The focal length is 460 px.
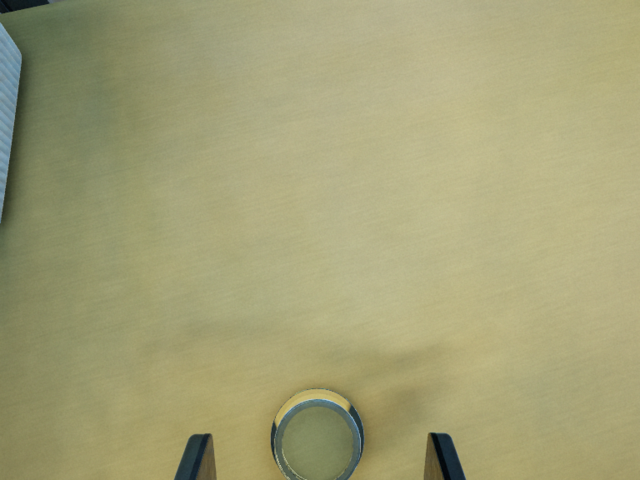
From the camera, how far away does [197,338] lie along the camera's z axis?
0.852 ft

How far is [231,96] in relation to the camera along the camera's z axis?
0.312 metres

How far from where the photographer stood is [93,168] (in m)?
0.293

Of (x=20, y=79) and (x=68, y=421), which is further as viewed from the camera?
(x=20, y=79)

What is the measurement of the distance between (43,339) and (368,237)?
0.195 m

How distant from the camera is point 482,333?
0.262 meters

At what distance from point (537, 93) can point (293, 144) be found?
170mm

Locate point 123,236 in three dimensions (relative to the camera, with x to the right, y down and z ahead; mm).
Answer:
(-119, -2, 279)

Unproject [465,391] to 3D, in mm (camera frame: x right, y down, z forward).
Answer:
(79, 83, 252)

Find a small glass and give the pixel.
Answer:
(308, 418)

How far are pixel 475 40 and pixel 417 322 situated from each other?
8.16 inches

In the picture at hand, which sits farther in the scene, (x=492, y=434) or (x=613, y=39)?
(x=613, y=39)

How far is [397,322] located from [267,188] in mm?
114

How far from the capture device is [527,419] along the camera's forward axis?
24.7cm

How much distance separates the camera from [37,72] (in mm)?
317

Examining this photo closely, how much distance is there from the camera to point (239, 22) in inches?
13.07

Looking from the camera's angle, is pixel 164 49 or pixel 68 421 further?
pixel 164 49

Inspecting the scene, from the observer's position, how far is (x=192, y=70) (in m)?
0.318
